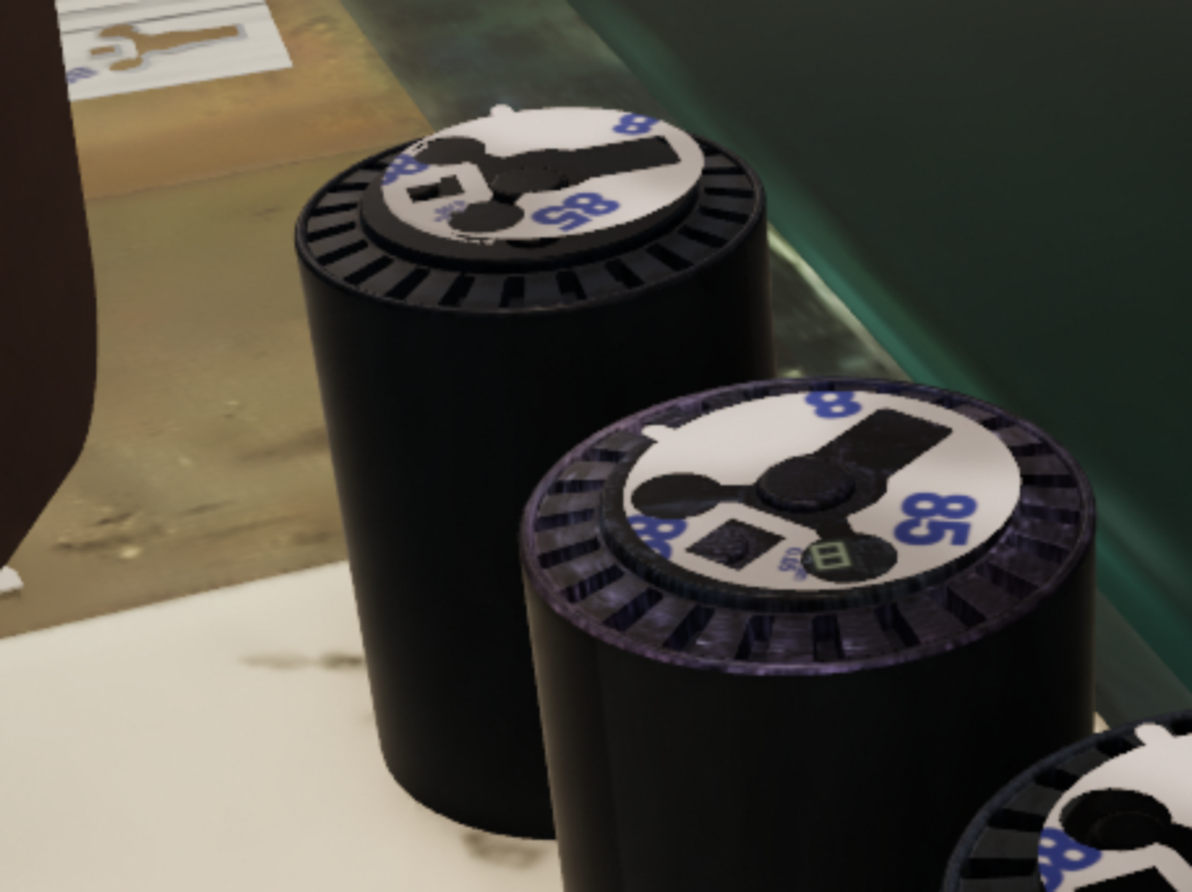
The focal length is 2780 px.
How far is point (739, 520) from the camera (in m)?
0.283
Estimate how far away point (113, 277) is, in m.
0.538
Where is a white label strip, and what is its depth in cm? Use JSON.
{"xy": [105, 9], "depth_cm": 65.3}
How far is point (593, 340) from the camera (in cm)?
34.0
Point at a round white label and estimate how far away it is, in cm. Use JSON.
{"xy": [640, 194], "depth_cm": 34.9}
